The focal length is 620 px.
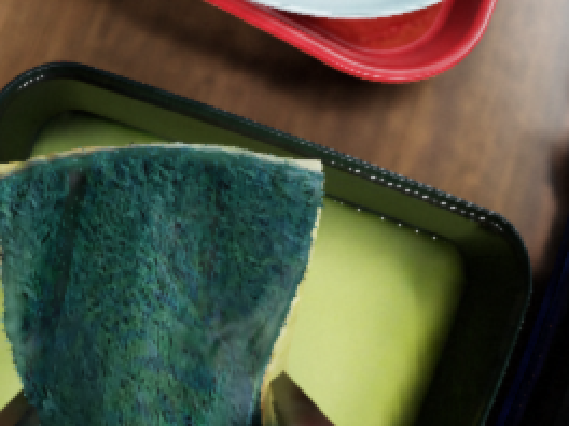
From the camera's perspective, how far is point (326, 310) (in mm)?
219

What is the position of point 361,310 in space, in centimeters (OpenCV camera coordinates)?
(2.8, 3.5, 22.1)

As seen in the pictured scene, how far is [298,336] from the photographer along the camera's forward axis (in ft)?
0.71

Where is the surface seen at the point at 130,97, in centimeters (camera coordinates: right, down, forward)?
(-4.6, -3.5, 17.9)

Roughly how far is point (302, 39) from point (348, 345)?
0.360 feet

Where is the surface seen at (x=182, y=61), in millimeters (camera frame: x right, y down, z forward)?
(-37, -57, 223)

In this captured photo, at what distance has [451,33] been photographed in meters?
0.23

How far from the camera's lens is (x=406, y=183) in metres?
0.19

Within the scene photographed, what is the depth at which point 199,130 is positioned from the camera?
0.19 meters

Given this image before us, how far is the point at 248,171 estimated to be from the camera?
0.08 metres

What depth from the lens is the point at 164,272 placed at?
0.07m

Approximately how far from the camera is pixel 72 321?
7.5 cm

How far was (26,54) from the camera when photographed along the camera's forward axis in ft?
0.70
